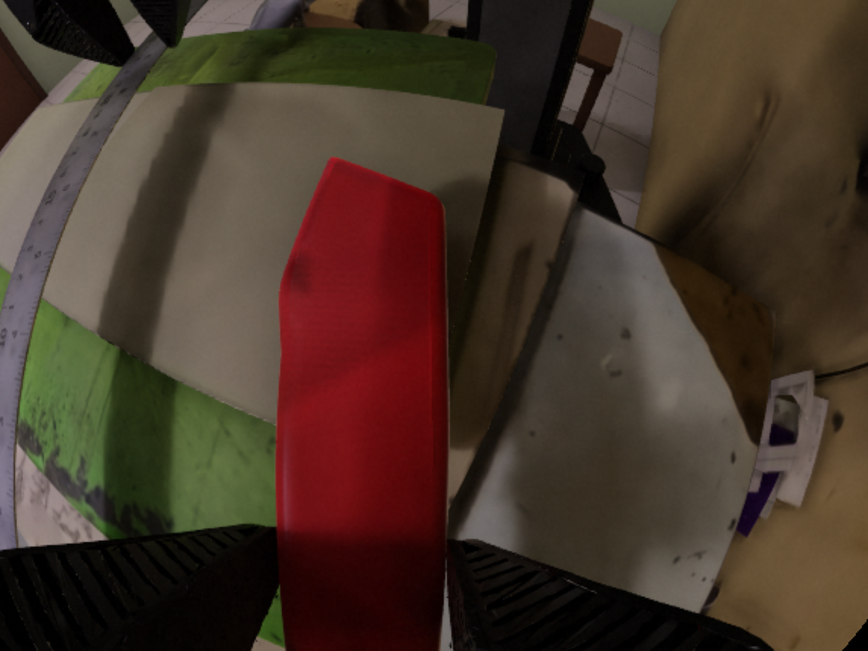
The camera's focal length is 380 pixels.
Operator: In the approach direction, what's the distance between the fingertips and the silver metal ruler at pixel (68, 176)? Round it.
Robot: 2cm
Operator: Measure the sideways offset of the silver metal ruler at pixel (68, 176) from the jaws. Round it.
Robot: 11cm left
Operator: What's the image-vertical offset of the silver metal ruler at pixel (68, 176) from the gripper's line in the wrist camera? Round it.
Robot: 9cm up
